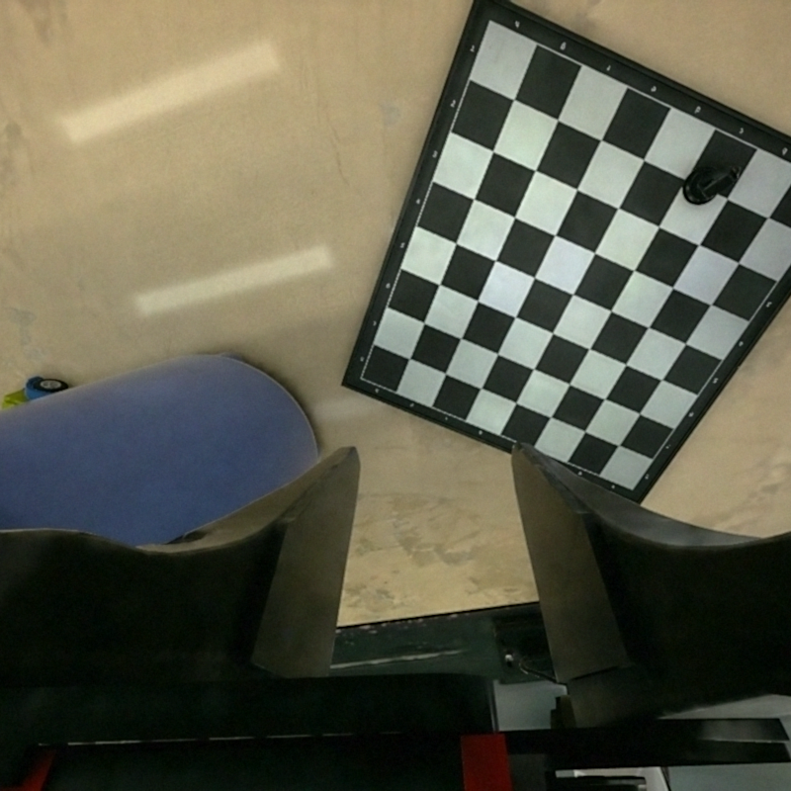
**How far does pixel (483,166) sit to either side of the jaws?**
right by 1.7 in

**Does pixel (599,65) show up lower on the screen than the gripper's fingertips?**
no

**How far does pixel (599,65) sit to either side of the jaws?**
right by 4.8 in

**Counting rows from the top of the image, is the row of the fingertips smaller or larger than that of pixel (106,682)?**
smaller

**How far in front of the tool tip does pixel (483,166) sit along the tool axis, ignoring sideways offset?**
roughly 10.3 in

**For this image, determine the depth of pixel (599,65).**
roughly 11.7 in

